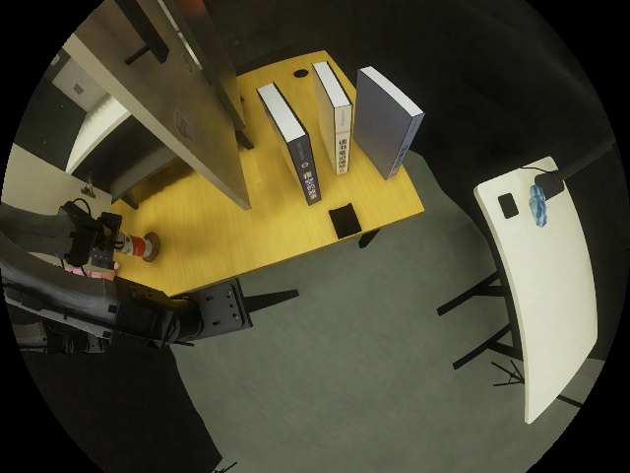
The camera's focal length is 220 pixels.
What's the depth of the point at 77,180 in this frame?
34.1 cm.
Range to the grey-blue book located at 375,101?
37.0 cm.
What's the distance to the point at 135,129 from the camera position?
55.3 cm.
